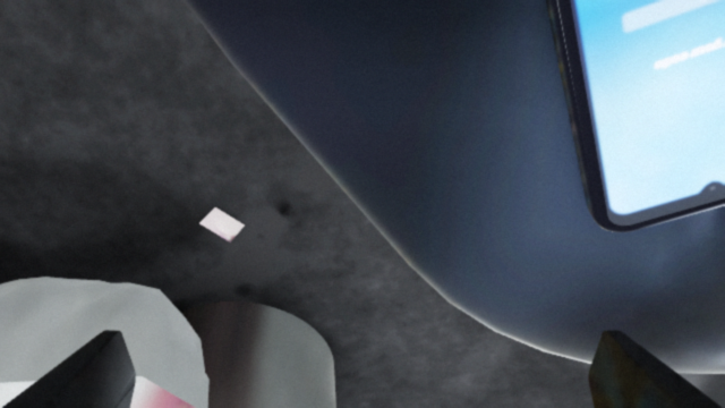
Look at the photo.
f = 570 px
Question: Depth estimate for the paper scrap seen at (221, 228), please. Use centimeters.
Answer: Roughly 71.6 cm.

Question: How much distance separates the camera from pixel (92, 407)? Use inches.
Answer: Around 3.7 in.

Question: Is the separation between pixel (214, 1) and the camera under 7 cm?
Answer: no

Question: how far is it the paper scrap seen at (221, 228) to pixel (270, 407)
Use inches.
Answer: Around 8.8 in, point to point.

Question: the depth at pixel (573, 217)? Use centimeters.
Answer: The depth is 21.7 cm.

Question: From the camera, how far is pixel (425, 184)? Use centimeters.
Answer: Maybe 20.7 cm.

